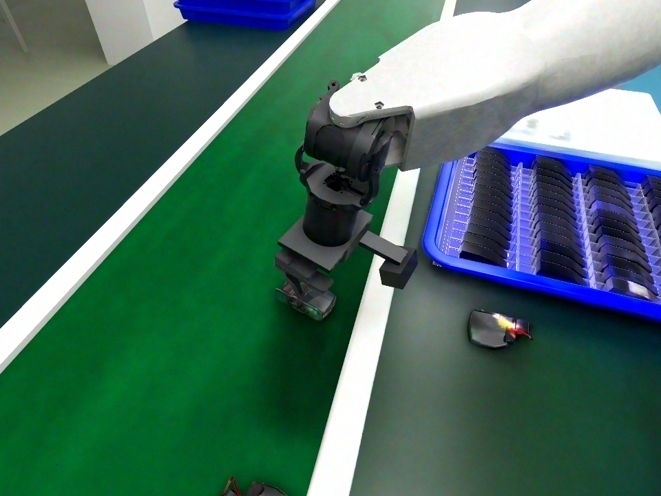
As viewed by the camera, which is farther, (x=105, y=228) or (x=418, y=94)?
(x=105, y=228)

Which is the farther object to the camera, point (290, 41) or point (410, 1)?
point (410, 1)

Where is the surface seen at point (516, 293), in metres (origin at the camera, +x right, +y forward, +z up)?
(0.259, 0.583, -0.063)

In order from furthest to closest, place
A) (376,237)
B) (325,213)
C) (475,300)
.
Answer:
(475,300) > (376,237) > (325,213)

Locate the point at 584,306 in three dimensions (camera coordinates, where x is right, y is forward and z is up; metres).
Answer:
(0.345, 0.570, -0.079)

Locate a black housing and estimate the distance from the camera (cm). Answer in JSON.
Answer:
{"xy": [552, 257], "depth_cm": 57.2}

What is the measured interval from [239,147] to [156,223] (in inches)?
10.19

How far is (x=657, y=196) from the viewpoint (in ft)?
2.212

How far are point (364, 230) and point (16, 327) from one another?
0.466 m

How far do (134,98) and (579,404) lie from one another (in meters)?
1.066

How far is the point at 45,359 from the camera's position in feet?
1.616

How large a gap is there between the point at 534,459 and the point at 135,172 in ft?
2.507

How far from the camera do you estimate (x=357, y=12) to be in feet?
4.902

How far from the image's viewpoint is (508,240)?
62.1cm

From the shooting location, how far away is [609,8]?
339 millimetres

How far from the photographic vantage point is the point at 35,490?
0.394m

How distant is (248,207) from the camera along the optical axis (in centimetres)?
70.7

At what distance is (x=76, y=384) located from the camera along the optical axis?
472 mm
